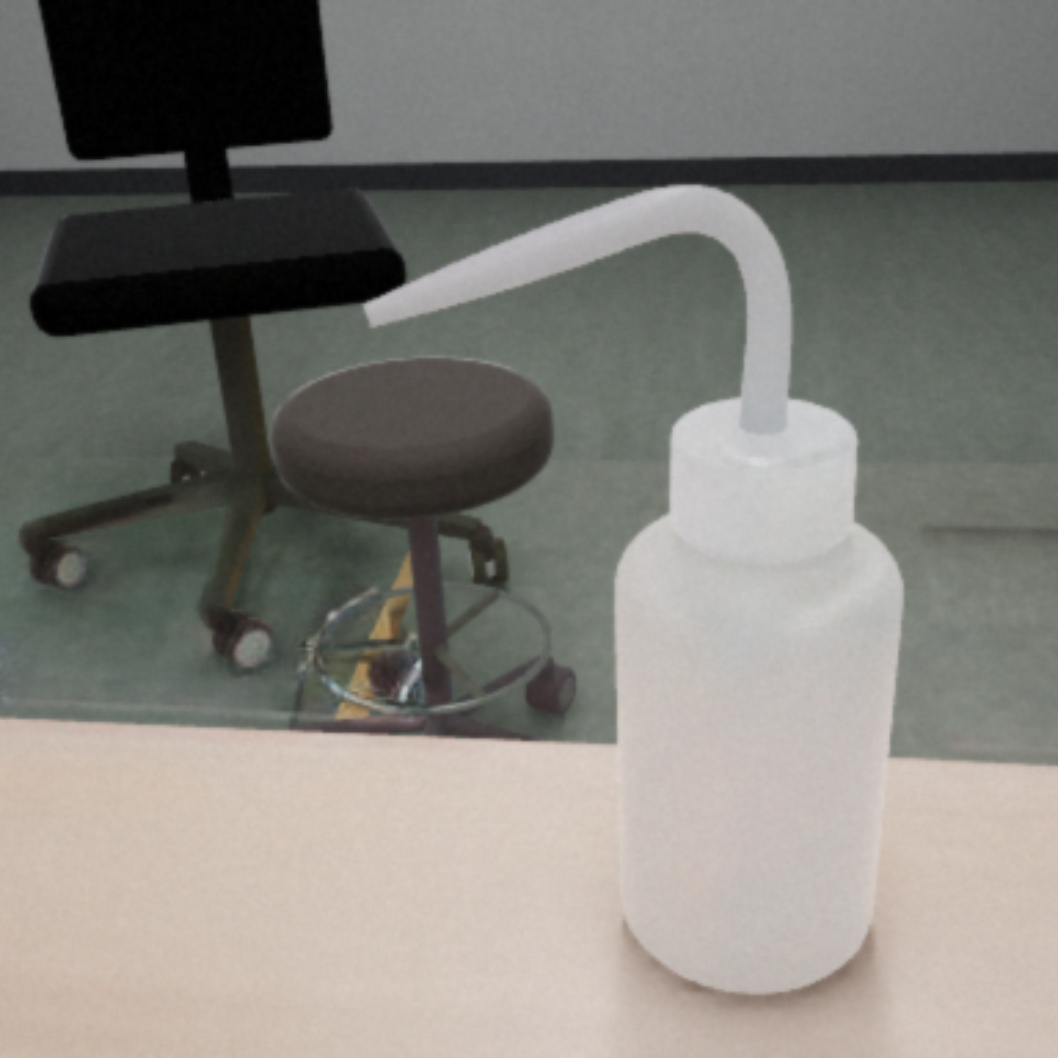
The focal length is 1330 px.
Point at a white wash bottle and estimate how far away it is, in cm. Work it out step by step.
Pixel: (742, 905)
Endpoints: (617, 752), (886, 760)
Size in pixels = √((886 - 617)² + (760 - 752)²) = 269 px
Real size ≈ 4.9 cm
Distance = focal length × real size / size in pixels = 1330 × 4.9 / 269 = 24.2 cm
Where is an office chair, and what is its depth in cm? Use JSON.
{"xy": [150, 265], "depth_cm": 161.2}
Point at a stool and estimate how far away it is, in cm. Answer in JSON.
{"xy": [387, 467], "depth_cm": 119.5}
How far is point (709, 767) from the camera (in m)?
0.23
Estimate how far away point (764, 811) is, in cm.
23.0
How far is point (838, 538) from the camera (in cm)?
22.3
